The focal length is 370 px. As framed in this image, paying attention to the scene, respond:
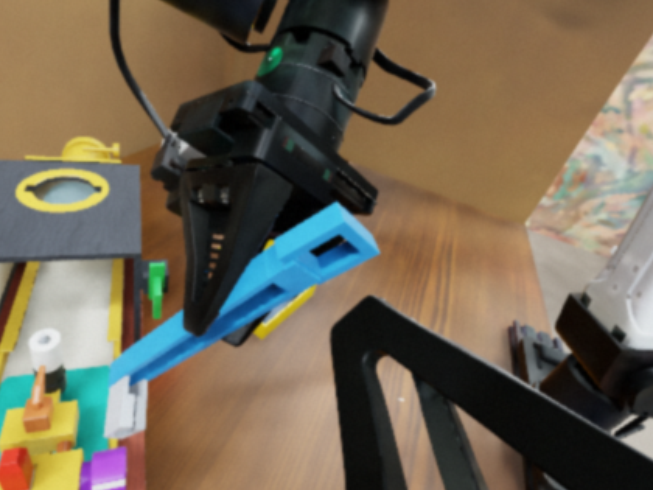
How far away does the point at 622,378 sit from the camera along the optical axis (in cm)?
38.9

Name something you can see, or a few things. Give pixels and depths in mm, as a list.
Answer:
- white cylinder (53, 347): 236 mm
- orange block (31, 419): 218 mm
- thumbscrew (98, 483): 210 mm

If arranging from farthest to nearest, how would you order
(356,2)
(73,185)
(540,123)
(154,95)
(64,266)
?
(540,123) → (154,95) → (64,266) → (73,185) → (356,2)

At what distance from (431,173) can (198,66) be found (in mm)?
608

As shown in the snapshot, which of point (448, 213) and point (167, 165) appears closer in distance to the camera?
point (167, 165)

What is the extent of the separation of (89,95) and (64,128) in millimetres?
71

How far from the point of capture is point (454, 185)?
37.19 inches

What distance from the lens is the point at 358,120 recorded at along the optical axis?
3.042 ft

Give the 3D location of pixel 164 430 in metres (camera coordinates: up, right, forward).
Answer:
(-0.172, -0.157, 0.342)

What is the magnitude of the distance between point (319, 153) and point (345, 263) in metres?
0.051

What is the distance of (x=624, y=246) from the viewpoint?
14.15 inches

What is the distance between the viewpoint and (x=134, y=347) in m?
0.193

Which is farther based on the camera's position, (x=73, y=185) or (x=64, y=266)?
(x=64, y=266)

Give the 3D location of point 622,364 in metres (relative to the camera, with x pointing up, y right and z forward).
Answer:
(-0.096, 0.238, 0.377)

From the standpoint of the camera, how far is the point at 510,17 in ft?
2.477

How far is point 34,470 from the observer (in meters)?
0.203

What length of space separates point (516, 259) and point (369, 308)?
2.573 feet

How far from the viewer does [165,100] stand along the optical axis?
742mm
